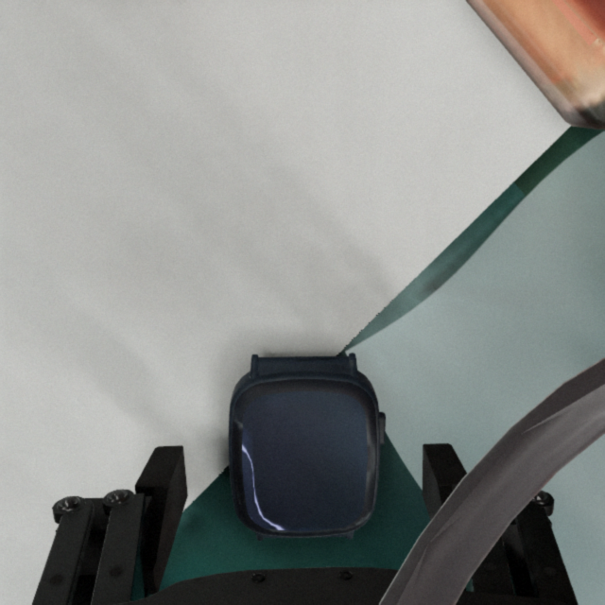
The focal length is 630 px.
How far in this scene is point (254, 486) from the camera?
0.17 metres

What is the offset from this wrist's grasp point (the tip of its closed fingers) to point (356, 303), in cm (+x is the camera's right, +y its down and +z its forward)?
(1.5, -4.4, 1.0)

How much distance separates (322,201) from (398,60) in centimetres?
4.0

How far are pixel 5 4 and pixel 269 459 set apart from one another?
13.3 centimetres

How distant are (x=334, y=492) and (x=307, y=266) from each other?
0.207 ft

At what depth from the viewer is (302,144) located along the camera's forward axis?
0.16m

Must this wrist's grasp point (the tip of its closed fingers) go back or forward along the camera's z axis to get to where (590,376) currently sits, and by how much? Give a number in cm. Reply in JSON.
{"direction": "back", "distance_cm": 13.6}

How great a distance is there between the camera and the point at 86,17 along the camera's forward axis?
0.16 metres

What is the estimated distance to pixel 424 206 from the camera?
0.17 meters

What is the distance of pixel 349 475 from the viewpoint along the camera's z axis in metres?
0.17

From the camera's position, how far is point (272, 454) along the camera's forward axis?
17.2 cm

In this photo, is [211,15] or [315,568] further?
[211,15]

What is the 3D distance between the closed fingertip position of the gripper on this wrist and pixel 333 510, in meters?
0.02

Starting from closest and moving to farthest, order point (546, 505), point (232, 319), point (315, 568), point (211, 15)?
point (315, 568)
point (546, 505)
point (211, 15)
point (232, 319)

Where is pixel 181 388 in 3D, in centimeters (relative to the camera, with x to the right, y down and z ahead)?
(-3.5, 2.5, 18.3)

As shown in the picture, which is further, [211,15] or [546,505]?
[211,15]

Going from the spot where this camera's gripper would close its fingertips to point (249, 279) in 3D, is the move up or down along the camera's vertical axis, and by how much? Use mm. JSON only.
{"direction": "up", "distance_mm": 51}

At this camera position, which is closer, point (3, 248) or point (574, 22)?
point (574, 22)

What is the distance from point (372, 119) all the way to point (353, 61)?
15mm

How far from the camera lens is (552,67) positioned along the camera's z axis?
0.466ft

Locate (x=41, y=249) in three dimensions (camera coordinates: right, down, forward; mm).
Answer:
(-71, -14, 172)

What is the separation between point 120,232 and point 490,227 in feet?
0.33

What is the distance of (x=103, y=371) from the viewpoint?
18.1 centimetres

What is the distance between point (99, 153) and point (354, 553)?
0.14m

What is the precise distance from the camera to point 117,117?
0.16 m

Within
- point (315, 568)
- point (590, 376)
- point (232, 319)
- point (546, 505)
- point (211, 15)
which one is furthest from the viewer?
point (232, 319)

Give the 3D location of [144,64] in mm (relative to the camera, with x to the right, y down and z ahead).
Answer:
(-40, -60, 159)
